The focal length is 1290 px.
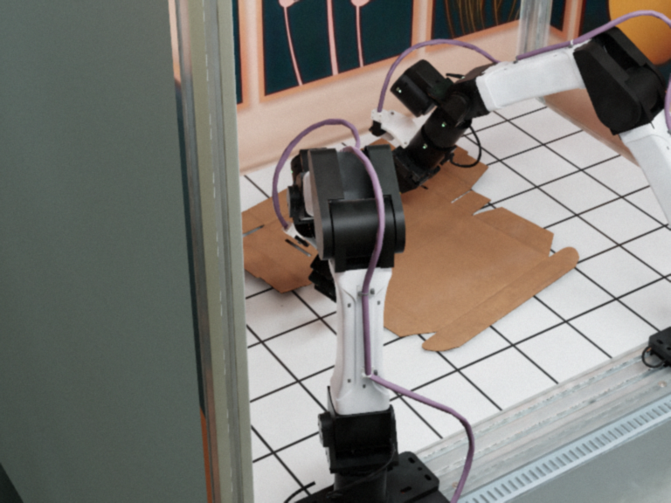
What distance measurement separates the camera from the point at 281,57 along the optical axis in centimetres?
217.6

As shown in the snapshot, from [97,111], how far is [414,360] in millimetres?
974

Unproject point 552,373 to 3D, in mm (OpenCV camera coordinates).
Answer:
(303, 170, 1793)

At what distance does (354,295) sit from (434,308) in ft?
1.71

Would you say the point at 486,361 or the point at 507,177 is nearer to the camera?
the point at 486,361

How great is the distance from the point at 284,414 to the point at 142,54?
98.0 cm

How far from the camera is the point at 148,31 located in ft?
2.58

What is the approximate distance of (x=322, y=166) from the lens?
138.7 cm

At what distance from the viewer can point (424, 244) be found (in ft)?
6.68

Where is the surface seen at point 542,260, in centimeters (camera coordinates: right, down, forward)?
(32.2, 1.4, 200.2)

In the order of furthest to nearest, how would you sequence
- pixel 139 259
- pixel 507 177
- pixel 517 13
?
pixel 517 13 > pixel 507 177 > pixel 139 259

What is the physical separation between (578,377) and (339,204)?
57.9cm

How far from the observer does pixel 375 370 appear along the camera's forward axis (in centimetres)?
145.1

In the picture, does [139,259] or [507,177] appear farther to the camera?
[507,177]

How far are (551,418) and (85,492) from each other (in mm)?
670

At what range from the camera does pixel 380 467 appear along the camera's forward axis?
1.52 metres

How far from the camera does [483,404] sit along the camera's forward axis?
5.710 feet

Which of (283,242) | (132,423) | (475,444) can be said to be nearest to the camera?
(132,423)

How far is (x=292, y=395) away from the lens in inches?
69.04

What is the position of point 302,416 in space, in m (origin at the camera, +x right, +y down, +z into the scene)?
(-0.044, 0.220, 1.720)

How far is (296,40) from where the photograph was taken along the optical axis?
2.18 metres

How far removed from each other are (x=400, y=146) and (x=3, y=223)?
2.780 feet

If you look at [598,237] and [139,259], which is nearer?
[139,259]
